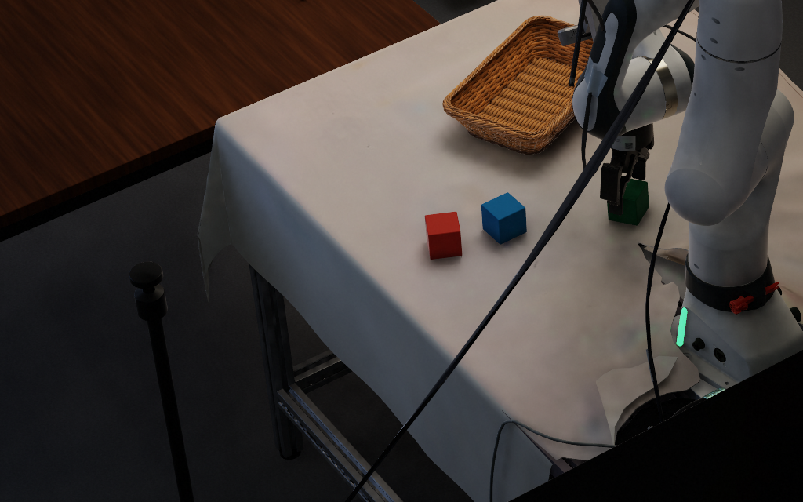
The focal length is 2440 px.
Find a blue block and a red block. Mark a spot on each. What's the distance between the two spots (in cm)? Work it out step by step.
Blue block: at (498, 212), depth ≈ 370.5 cm
Red block: at (447, 242), depth ≈ 369.0 cm
Difference in the image plane ≈ 9.0 cm
Depth difference = 370.5 − 369.0 = 1.5 cm
Distance = √(difference in the image plane² + depth difference²) = √(9.0² + 1.5²) = 9.1 cm
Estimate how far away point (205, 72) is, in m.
4.163
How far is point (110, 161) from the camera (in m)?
3.990
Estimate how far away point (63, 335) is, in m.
4.774
